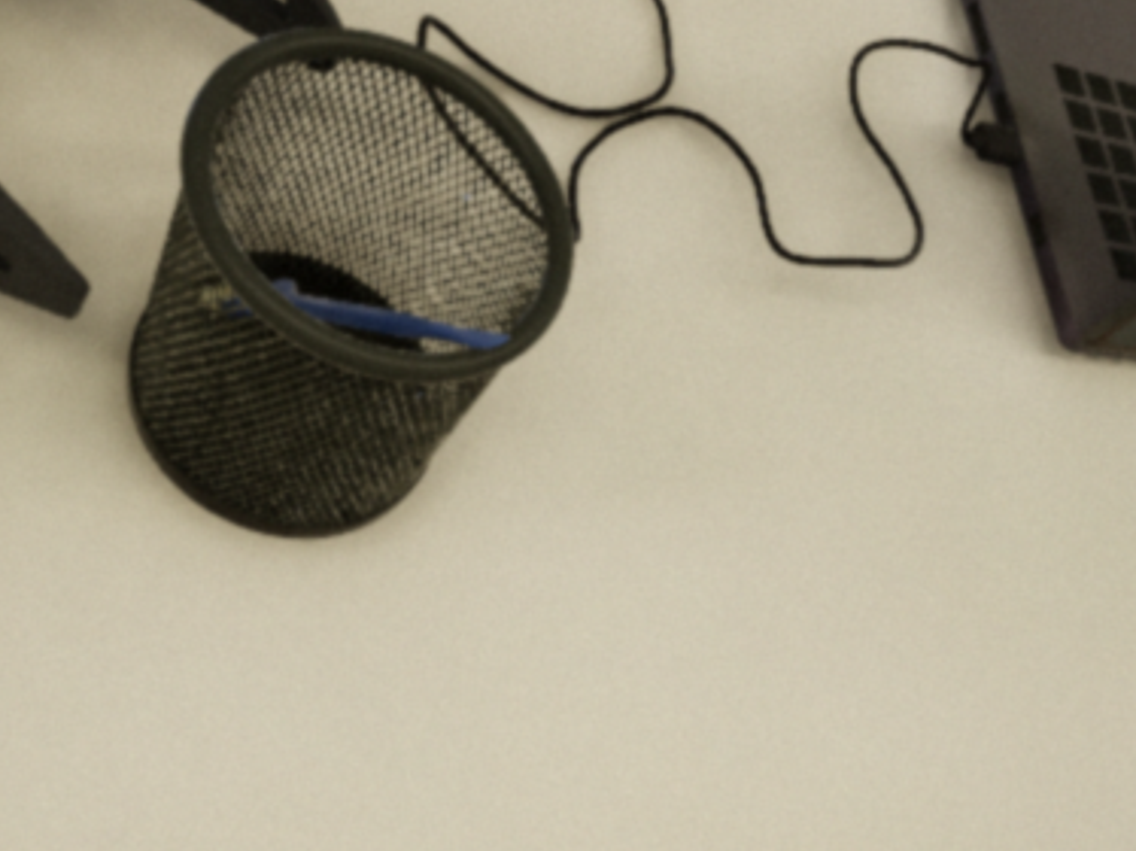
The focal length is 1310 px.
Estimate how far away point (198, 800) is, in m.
0.32
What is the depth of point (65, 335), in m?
0.34
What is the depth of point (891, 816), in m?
0.41
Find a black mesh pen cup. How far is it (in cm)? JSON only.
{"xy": [405, 378], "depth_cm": 27.1}
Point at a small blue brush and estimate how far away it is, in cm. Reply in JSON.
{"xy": [393, 317], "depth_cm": 30.1}
